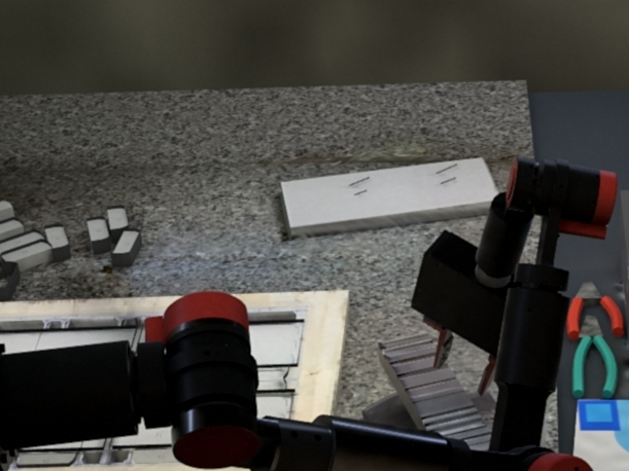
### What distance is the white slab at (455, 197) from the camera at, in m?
About 2.54 m.

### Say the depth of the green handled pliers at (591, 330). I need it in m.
About 2.28 m.

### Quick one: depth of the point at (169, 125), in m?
About 2.86 m.

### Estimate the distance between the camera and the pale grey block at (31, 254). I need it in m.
About 2.50 m.

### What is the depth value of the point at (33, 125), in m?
About 2.90 m.

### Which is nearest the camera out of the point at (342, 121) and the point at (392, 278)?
The point at (392, 278).

